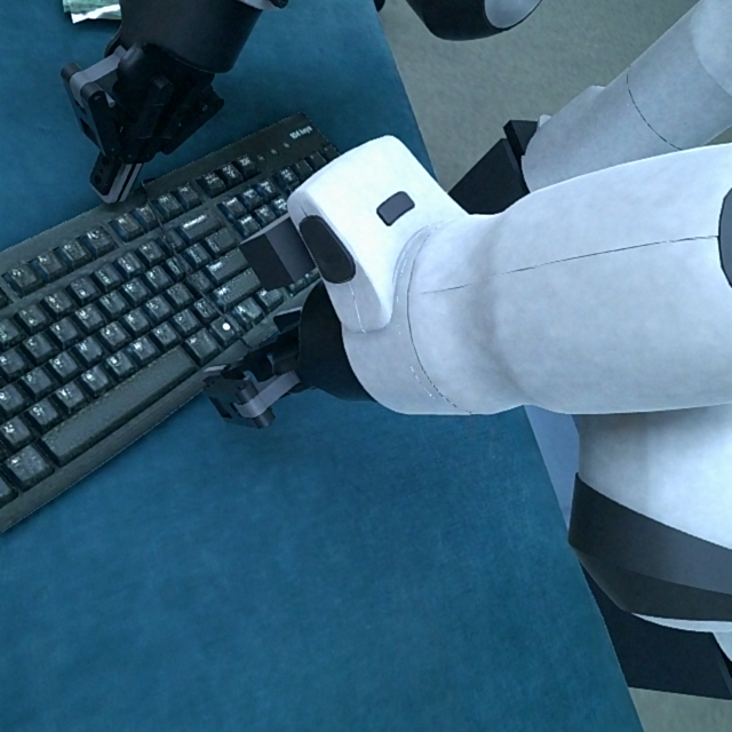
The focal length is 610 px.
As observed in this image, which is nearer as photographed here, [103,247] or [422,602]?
[103,247]

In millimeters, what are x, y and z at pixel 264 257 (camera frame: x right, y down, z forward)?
(-45, -48, 273)

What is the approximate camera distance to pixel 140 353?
16.77 inches

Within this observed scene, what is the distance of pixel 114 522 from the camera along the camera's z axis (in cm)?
40.4

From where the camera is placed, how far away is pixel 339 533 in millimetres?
471

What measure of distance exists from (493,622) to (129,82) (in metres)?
0.47

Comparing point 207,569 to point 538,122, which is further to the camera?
point 538,122

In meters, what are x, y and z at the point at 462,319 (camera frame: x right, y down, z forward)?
(0.036, -0.017, 0.230)

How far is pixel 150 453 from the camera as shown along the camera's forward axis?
42.9 centimetres

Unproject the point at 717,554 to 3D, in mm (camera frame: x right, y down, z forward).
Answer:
(131, 70, 229)

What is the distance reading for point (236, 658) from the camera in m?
0.41

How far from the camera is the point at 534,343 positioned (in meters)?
0.20

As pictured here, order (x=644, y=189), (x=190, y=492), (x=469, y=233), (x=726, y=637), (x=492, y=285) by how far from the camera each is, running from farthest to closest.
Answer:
(x=726, y=637)
(x=190, y=492)
(x=469, y=233)
(x=492, y=285)
(x=644, y=189)

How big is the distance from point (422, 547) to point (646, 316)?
0.36 m

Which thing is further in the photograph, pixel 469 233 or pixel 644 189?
pixel 469 233

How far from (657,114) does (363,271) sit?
47.8 centimetres

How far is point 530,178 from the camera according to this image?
70.2cm

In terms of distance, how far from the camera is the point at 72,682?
365 mm

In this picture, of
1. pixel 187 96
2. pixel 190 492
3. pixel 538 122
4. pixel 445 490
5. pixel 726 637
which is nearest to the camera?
pixel 187 96

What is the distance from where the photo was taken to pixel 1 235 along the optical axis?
1.421 ft

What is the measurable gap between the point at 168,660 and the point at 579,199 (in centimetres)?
36.5

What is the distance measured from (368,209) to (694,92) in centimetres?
45.6

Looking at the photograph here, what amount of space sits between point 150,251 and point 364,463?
23.3 cm
